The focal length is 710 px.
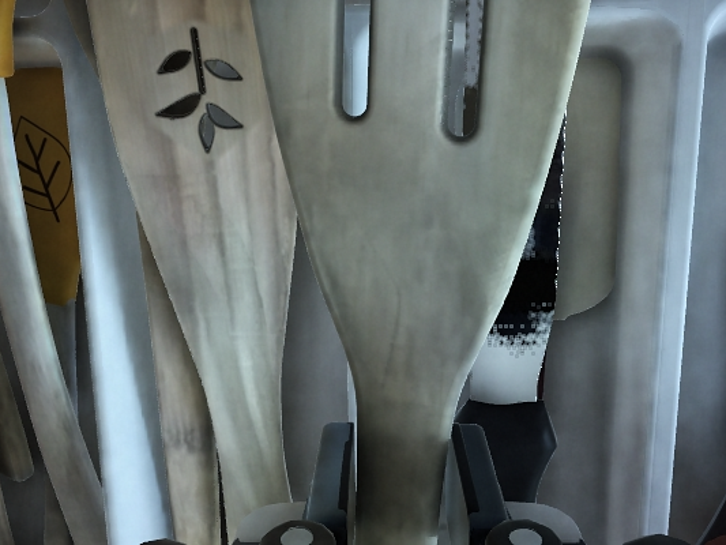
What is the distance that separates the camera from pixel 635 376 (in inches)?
8.86

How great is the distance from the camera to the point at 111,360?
25.1cm

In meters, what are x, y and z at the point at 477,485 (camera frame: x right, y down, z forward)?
(0.020, 0.038, 0.126)

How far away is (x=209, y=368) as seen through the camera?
0.804 feet

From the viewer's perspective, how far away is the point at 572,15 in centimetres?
11.8

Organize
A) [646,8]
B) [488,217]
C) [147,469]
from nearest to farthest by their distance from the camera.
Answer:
[488,217], [646,8], [147,469]

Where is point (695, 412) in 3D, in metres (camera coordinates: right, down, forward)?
(0.118, 0.050, 0.250)

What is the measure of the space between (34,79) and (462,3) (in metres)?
0.167

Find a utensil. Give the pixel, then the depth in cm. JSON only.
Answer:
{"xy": [78, 484], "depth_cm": 28.1}

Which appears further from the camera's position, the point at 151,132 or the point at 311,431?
the point at 311,431

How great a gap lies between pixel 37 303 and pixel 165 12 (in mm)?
112

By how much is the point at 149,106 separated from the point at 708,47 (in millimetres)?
174

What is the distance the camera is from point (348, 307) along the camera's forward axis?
5.43 inches

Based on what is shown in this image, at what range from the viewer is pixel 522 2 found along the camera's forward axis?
0.120 m

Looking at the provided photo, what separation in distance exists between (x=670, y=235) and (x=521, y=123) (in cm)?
10.0

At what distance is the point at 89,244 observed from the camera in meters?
0.239

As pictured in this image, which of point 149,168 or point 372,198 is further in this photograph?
point 149,168

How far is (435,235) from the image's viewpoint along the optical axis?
0.130 m

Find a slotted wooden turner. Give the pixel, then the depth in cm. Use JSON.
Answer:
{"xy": [401, 312], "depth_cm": 13.5}
